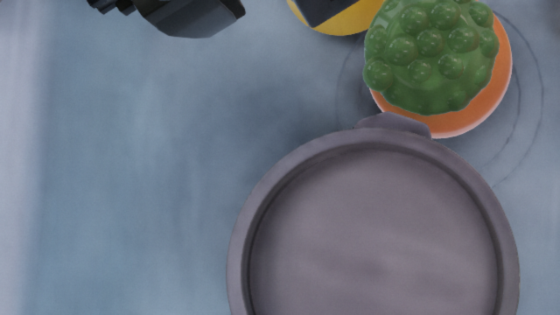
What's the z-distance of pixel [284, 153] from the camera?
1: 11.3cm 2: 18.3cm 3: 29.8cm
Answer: 3
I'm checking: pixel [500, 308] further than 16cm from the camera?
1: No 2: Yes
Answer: 2
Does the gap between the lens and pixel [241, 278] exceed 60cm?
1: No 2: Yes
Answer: 1
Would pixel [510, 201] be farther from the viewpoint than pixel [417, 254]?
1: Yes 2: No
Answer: 1
